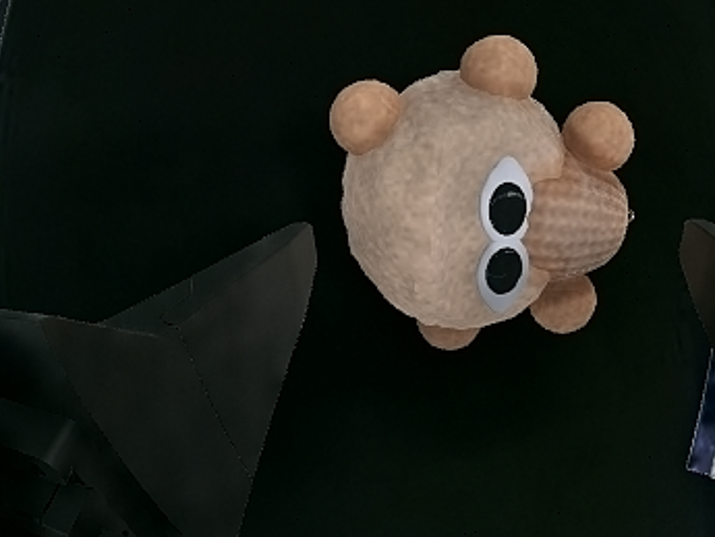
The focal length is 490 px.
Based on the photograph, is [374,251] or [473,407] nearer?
[374,251]

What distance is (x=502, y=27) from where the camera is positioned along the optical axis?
166 mm

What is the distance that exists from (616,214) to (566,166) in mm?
17

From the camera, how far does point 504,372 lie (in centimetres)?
15.3

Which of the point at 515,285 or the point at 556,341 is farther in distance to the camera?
the point at 556,341

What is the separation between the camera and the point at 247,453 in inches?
3.39

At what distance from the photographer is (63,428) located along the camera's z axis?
0.171ft

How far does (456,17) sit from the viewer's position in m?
0.162

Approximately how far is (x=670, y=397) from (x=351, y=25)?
7.37 inches

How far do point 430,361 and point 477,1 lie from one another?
0.134 m

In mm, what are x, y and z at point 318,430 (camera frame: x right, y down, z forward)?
(-13, 47, 141)

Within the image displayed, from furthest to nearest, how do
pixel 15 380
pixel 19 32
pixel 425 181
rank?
pixel 19 32
pixel 425 181
pixel 15 380

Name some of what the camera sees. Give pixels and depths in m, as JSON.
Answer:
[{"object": "plush keychain", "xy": [465, 235], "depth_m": 0.105}]

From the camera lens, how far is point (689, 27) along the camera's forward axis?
0.189 meters

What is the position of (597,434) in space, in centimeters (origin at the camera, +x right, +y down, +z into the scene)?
(8.5, 6.2, 15.7)

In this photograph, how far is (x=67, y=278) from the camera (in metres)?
0.132

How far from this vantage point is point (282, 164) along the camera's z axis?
5.76 inches

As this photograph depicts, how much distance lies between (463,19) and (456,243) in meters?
0.105
